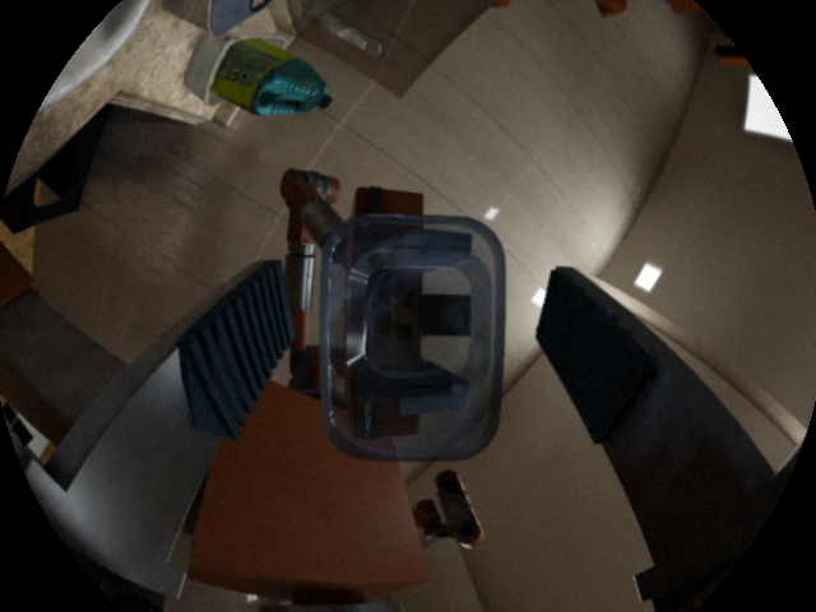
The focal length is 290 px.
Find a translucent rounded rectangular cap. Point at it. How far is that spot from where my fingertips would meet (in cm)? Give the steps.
Where the fingertips would meet: at (414, 302), depth ≈ 7.7 cm
Translucent rounded rectangular cap: at (437, 290), depth ≈ 9.7 cm
Forward = object depth − fingertip depth = 9.7 − 7.7 = 2.0 cm
Right of the fingertips ≈ 0.8 cm
Down from the fingertips ≈ -0.4 cm
Straight-line distance = √(forward² + right² + down²) = √(2.0² + 0.8² + (-0.4)²) = 2.2 cm
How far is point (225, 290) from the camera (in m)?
0.055
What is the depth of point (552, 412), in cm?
108.6
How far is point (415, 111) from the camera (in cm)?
72.9
